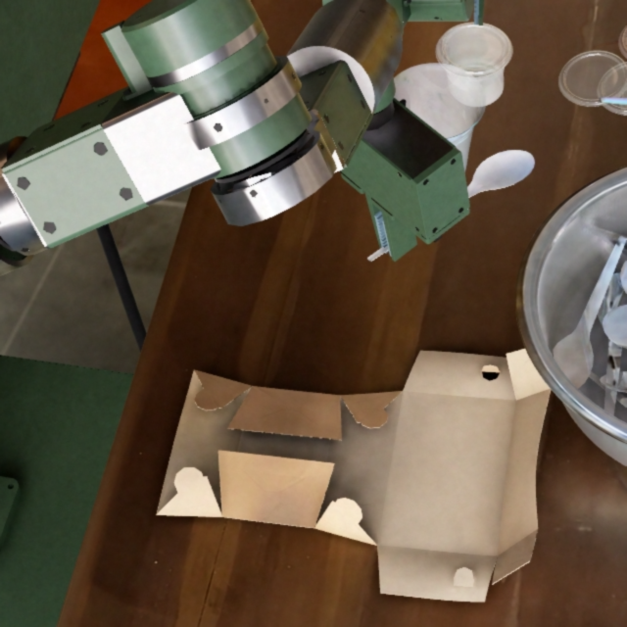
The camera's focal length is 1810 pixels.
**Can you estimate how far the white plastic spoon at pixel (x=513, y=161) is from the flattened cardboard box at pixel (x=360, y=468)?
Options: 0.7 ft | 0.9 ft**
0.9 ft

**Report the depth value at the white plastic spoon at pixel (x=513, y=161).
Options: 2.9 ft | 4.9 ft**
4.9 ft

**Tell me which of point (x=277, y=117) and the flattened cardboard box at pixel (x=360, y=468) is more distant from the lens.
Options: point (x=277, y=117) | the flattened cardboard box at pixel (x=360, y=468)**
the flattened cardboard box at pixel (x=360, y=468)

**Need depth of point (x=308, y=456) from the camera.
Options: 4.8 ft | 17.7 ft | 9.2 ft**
4.8 ft

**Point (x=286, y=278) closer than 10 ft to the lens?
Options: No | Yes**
Yes

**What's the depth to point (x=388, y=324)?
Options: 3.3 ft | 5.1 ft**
5.1 ft

